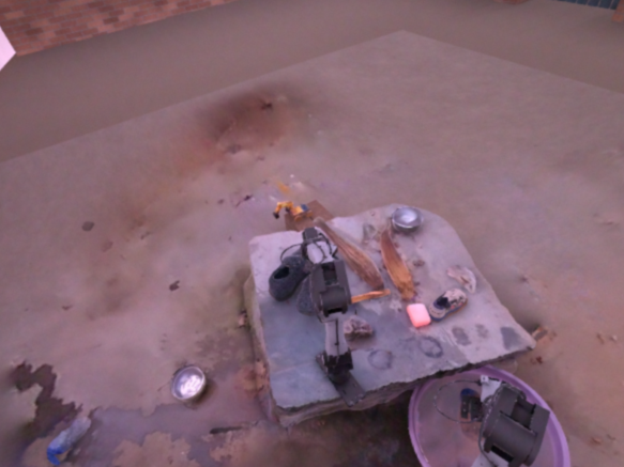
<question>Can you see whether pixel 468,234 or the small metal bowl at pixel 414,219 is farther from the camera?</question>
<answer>Pixel 468,234.</answer>
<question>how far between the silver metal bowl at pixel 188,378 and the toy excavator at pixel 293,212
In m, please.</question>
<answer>1.0 meters.</answer>
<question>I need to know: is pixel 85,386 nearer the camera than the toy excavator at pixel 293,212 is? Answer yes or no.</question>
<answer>Yes.</answer>
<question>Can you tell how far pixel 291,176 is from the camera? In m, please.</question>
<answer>2.6 meters.</answer>
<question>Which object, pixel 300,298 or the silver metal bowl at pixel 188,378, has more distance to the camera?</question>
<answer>The silver metal bowl at pixel 188,378.</answer>
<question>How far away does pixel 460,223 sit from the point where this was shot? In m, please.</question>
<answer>2.1 meters.</answer>
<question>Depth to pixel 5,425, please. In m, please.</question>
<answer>1.5 meters.</answer>
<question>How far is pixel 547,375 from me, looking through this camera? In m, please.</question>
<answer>1.5 meters.</answer>
